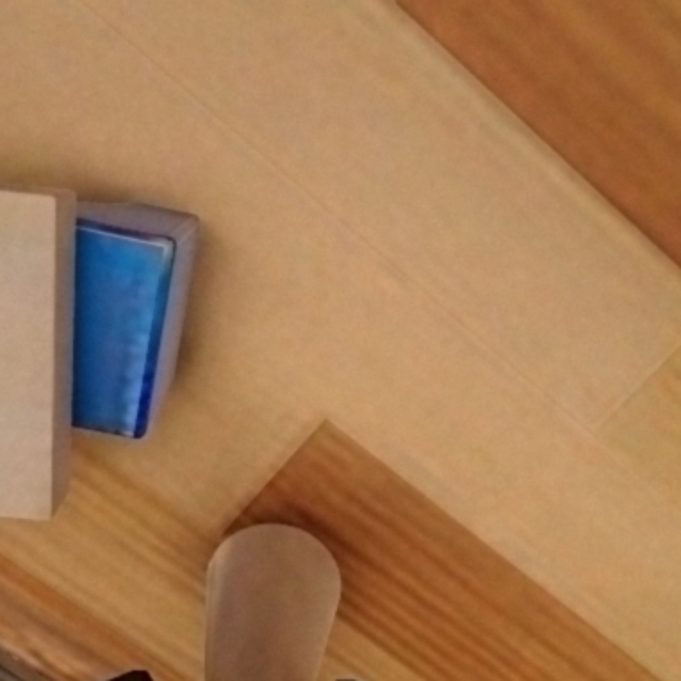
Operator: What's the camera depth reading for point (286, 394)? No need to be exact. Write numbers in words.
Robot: Five inches
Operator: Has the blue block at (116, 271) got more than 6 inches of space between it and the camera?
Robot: No
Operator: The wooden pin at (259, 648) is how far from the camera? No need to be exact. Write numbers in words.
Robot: Four inches
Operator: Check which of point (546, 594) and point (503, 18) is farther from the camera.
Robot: Point (546, 594)
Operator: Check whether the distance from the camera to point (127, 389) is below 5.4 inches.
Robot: Yes
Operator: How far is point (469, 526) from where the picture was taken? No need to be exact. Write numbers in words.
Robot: Six inches
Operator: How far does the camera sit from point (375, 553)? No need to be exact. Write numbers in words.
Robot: Six inches
